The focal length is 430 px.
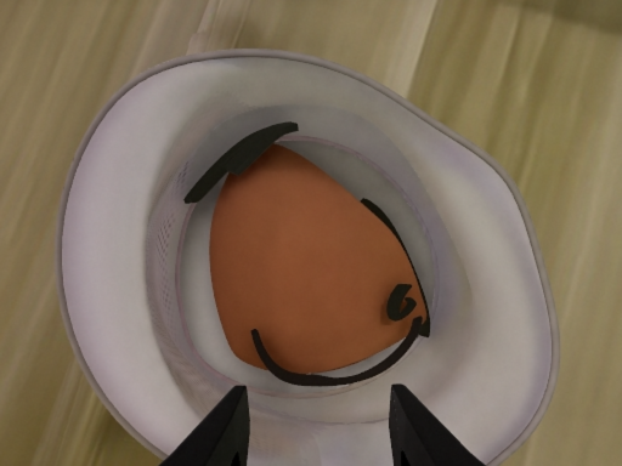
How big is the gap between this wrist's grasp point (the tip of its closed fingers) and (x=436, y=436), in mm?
37

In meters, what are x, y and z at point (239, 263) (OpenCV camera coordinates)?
(-0.042, 0.018, 0.250)

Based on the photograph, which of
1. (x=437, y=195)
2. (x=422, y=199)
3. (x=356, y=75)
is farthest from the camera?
(x=422, y=199)

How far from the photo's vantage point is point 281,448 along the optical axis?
0.183 m

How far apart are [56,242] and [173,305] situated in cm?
10.9

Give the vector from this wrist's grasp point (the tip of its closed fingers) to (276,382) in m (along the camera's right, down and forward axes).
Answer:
(-0.024, 0.051, 0.160)

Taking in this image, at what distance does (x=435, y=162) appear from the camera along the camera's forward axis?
18.3 centimetres

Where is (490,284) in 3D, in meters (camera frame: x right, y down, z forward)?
(0.079, 0.023, 0.188)

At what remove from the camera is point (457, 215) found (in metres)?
0.189

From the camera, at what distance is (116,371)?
6.44 inches

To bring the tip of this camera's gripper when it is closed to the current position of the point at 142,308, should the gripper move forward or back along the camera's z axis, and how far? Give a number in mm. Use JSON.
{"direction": "forward", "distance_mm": 58}

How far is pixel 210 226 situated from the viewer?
27.8 cm

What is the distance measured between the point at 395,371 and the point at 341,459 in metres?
0.078

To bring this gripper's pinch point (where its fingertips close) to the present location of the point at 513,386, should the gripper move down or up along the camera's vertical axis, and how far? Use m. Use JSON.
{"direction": "down", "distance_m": 0.023}

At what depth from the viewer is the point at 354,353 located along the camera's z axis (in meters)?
0.249

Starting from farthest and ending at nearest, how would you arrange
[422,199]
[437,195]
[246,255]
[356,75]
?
[422,199], [246,255], [437,195], [356,75]

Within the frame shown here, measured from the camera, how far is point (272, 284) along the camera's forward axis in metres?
0.244

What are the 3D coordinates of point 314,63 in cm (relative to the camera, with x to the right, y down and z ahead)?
(0.1, -6.2, 15.7)

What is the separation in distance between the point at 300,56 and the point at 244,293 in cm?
14.3

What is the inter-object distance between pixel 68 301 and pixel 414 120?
0.156 m

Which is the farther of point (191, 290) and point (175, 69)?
point (191, 290)

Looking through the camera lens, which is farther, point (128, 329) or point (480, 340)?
point (480, 340)

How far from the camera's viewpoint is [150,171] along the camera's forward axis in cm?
16.8

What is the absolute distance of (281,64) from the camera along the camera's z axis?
0.540 ft

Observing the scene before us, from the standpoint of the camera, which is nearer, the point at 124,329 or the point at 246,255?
the point at 124,329

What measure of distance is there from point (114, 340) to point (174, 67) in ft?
0.348

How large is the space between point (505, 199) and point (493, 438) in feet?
0.338
